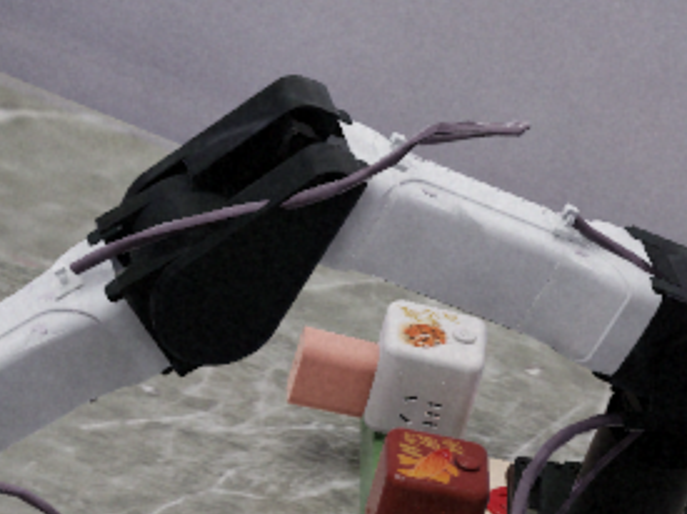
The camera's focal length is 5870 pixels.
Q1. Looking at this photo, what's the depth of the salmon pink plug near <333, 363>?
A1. 10.7 ft

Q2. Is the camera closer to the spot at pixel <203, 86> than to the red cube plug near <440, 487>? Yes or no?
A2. no

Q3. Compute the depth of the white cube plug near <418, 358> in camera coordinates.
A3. 10.6 ft

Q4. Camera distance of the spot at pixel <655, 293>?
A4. 9.4 ft

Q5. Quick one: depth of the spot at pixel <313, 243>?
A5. 9.2 ft

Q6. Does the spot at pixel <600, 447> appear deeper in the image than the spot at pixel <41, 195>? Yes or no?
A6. no

